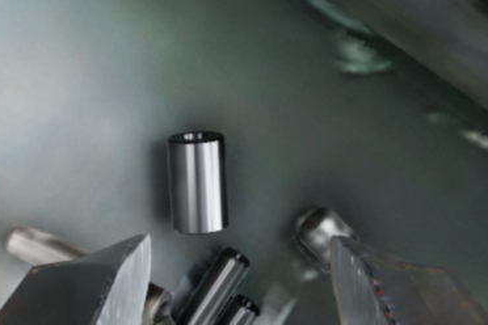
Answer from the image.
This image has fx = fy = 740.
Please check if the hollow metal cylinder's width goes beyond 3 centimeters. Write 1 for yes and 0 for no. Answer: 0
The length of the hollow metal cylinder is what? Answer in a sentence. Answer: Judging from the image, the hollow metal cylinder is about 2.8 centimeters long.
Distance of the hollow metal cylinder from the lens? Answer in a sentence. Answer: In camera coordinates, the hollow metal cylinder has a depth of 19.3 centimeters.
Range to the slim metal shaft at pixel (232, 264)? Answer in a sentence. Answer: The slim metal shaft at pixel (232, 264) sits 20.3 centimeters from the camera.
